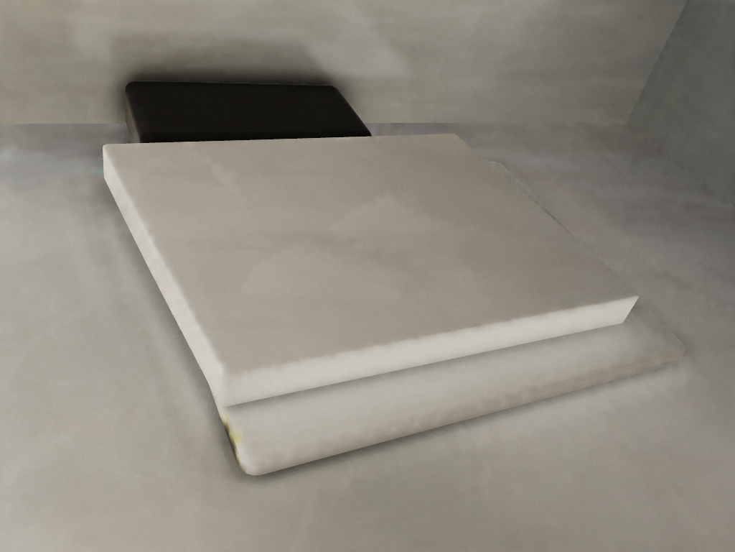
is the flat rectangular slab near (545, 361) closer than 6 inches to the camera no
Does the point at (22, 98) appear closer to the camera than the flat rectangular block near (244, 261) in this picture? no
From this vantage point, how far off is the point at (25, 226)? ~10 inches
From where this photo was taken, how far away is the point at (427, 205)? ~11 inches
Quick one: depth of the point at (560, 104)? ~17 inches
